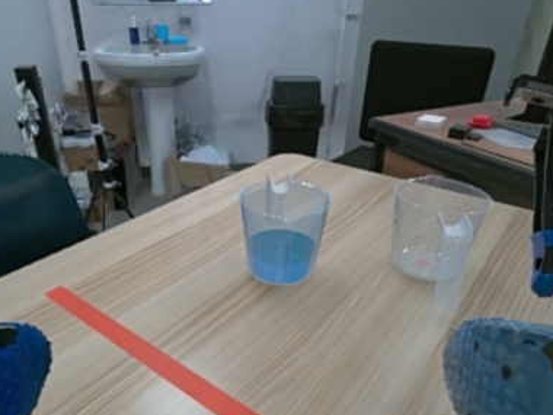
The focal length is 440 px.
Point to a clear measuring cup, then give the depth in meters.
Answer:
(450,227), 0.439 meters

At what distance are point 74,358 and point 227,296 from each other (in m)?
0.155

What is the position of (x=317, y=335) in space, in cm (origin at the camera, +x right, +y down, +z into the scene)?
(3.6, 11.7, 39.4)

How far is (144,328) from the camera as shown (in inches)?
15.28

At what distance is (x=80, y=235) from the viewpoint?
0.638 meters

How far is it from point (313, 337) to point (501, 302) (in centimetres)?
20.4

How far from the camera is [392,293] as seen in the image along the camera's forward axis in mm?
461

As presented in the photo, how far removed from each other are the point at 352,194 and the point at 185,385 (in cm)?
43.6

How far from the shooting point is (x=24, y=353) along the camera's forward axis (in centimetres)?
8.4

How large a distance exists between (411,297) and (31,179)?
0.520 m

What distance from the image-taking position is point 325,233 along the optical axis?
0.572 meters

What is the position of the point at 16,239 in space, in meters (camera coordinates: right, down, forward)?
(-0.367, 0.046, 0.591)

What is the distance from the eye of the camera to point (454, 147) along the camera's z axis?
2.864 ft

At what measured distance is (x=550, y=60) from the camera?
39.54 inches

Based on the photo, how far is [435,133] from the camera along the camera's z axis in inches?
37.48
